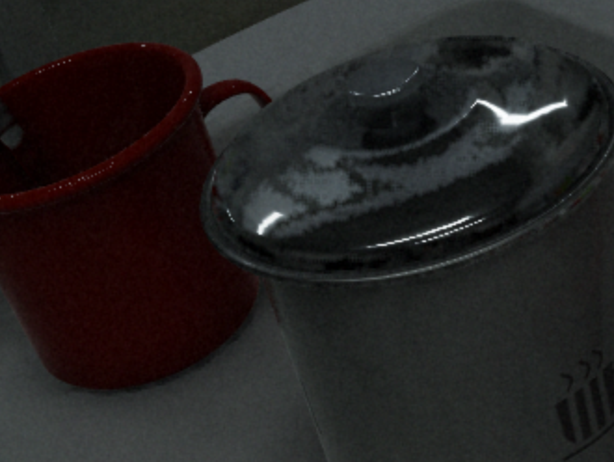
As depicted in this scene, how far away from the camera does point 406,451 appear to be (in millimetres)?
287

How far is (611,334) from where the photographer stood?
0.284m

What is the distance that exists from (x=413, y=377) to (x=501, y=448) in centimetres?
2.7

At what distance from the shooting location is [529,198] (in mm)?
259

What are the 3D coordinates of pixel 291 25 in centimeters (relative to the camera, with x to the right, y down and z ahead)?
(-0.8, -9.7, 63.1)

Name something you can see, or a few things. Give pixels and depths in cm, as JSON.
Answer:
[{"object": "white printed mug", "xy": [482, 410], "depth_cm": 27.6}]

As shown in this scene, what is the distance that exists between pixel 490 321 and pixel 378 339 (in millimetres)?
23

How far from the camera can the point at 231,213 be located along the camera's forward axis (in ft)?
0.928

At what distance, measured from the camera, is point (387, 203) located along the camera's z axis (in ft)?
0.865

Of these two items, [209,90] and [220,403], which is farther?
[209,90]

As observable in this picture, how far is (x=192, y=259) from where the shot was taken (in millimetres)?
402

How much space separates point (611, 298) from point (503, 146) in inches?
1.63

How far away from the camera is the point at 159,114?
0.444m

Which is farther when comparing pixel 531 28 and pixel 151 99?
pixel 531 28

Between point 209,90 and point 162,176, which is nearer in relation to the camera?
point 162,176

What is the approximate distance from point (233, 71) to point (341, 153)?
335mm

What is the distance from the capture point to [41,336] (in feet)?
1.355

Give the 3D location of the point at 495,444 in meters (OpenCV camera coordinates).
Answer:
(0.040, 0.045, 0.281)
